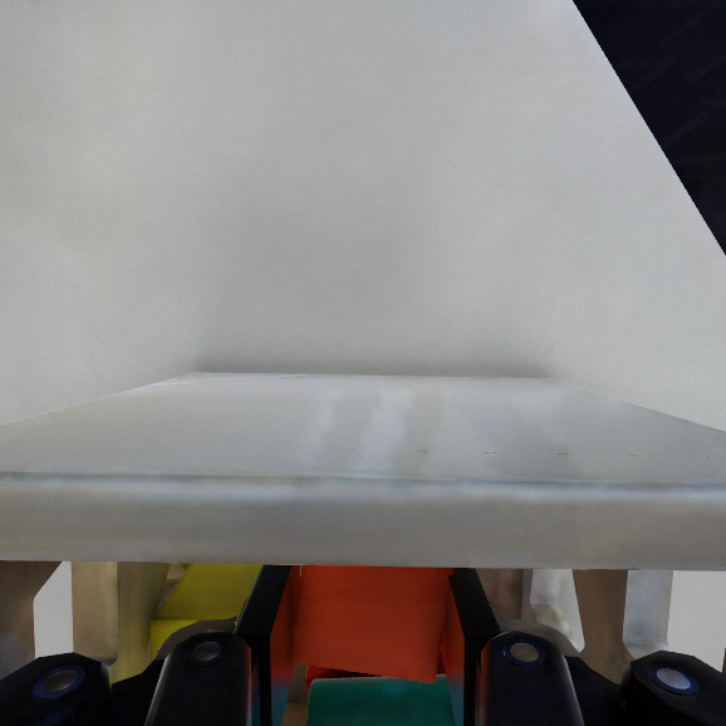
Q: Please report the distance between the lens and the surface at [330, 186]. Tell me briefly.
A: Somewhere near 204 millimetres.
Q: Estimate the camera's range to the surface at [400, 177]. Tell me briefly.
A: 204 millimetres or so.
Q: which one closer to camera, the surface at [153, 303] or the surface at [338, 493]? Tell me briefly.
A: The surface at [338, 493].
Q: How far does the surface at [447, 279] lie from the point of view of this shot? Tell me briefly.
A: That's 206 millimetres.
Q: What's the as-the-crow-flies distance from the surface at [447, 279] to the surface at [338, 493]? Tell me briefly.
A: Somewhere around 153 millimetres.
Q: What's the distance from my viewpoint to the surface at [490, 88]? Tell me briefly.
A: Around 201 millimetres.
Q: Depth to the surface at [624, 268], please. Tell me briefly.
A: Roughly 206 millimetres.
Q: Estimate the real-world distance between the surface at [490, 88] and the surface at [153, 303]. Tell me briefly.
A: I'd say 151 millimetres.
